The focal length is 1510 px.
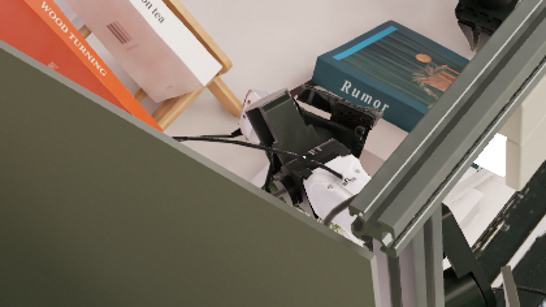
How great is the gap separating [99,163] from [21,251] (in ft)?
0.898

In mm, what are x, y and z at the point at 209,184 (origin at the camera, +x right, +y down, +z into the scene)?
(-38, 18, 905)

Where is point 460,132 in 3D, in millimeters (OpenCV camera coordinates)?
(103, -12, 827)

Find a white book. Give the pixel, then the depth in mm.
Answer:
(98, 5), 2027 mm

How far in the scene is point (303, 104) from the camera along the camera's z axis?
2.012m

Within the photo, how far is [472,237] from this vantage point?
6.440ft

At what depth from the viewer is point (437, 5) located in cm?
221.7

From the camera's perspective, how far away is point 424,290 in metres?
0.891

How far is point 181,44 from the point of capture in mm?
1988

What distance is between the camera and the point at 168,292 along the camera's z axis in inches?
42.71

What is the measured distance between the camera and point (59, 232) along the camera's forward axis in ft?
3.764

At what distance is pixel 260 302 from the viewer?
38.77 inches
